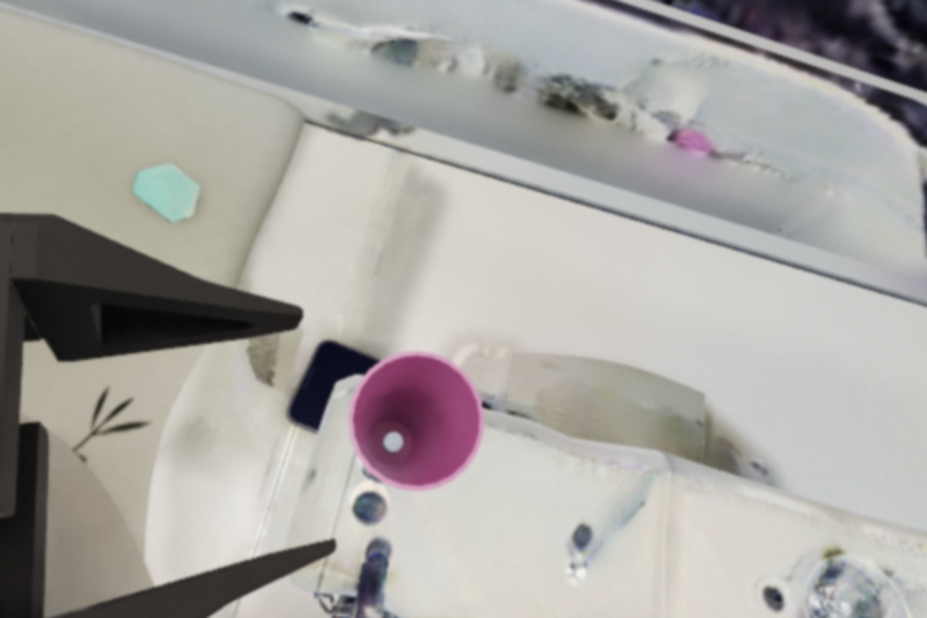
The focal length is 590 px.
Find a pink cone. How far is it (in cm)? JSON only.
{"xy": [410, 410], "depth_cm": 20.8}
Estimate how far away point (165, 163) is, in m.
0.502
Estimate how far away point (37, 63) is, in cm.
51.4
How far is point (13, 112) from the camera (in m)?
0.492
